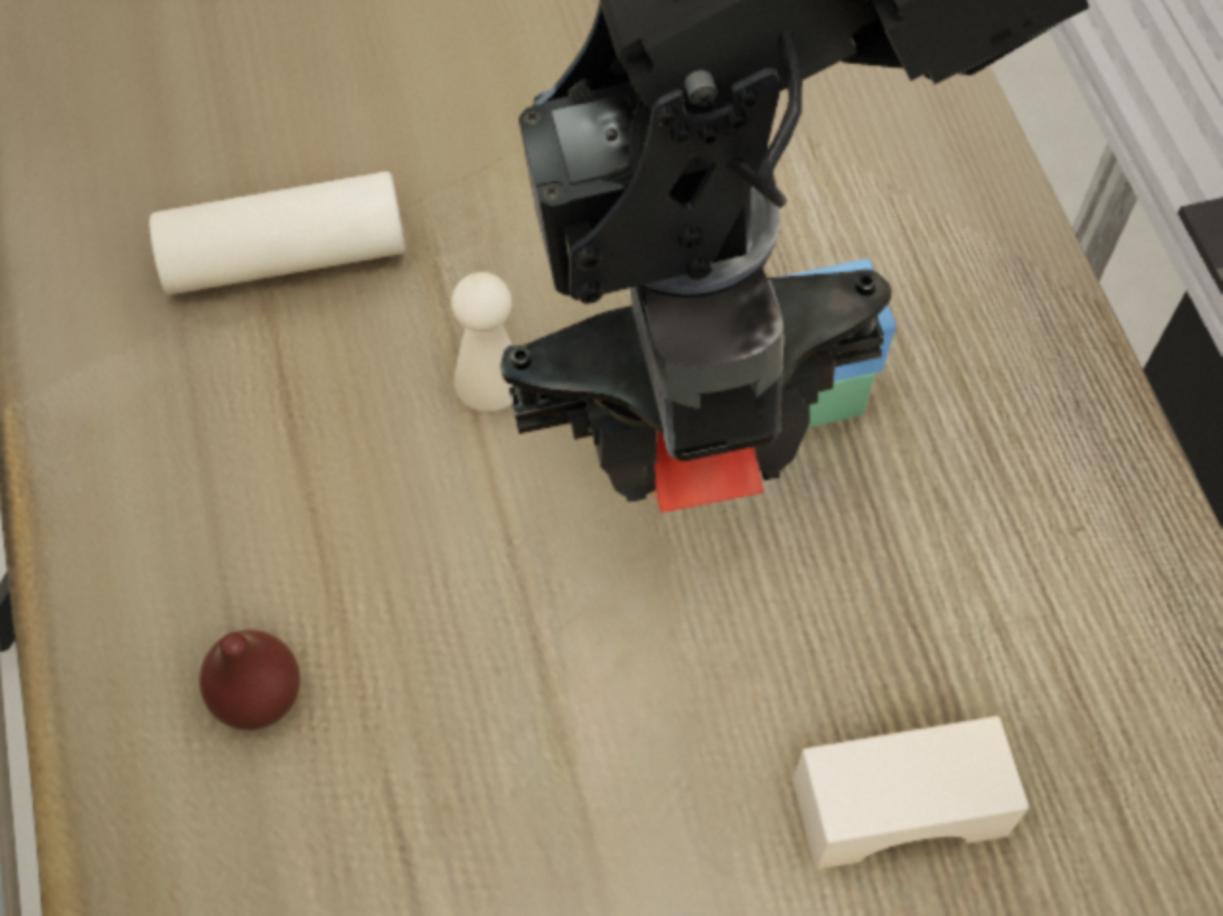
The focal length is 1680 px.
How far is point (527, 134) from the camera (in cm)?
36.9
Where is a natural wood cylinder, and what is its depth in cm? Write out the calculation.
Position in the image: (298, 226)
Opposite edges: (154, 254), (399, 211)
Apparent size = sqrt((399 - 154)^2 + (254 - 211)^2) = 249 px
True size ≈ 9.0 cm
Distance = focal length * true size / apparent size = 1680 * 9.0 / 249 = 60.7 cm
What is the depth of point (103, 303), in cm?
63.4
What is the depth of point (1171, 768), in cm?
52.6
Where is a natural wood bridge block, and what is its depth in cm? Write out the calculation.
Position in the image: (907, 805)
Opposite edges: (800, 810), (1018, 773)
Apparent size = sqrt((1018 - 800)^2 + (810 - 773)^2) = 221 px
True size ≈ 6.5 cm
Distance = focal length * true size / apparent size = 1680 * 6.5 / 221 = 49.4 cm
